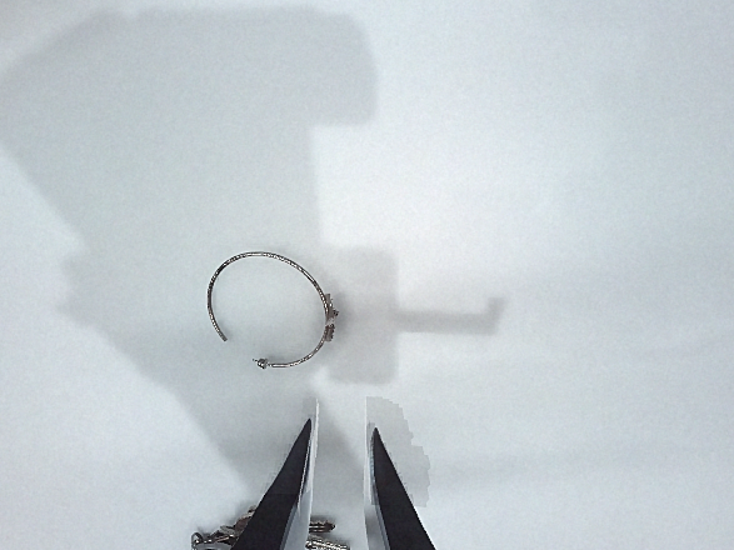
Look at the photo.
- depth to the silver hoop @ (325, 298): 14.4 cm
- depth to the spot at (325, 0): 11.0 cm
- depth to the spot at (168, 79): 12.0 cm
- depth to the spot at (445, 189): 13.2 cm
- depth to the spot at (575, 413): 17.2 cm
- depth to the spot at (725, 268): 14.1 cm
